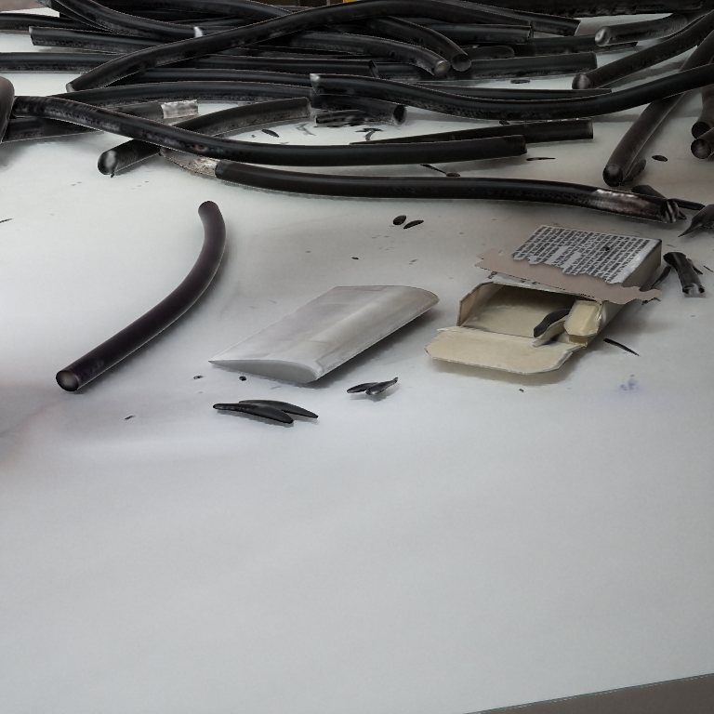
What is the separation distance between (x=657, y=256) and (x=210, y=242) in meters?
0.10

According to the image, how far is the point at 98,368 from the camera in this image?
19.77 inches

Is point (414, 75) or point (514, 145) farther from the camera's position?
point (414, 75)

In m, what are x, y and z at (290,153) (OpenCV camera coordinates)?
(-0.016, -0.049, 0.617)

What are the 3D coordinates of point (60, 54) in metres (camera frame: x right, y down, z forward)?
(-0.081, -0.083, 0.707)

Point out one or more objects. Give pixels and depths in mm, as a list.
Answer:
- translucent plastic block (364,323): 517 mm

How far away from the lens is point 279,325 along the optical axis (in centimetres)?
52.4

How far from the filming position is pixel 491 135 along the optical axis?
0.63 metres

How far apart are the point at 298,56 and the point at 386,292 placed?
0.18m

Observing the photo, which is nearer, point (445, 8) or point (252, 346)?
point (252, 346)

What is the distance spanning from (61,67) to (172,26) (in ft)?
0.11

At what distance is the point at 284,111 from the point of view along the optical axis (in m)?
0.66

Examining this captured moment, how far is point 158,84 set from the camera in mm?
677

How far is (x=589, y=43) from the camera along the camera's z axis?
2.336 ft

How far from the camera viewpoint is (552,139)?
25.16 inches

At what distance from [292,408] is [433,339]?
0.04 m

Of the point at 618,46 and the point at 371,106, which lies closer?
the point at 371,106

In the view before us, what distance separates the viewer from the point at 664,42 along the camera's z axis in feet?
2.29
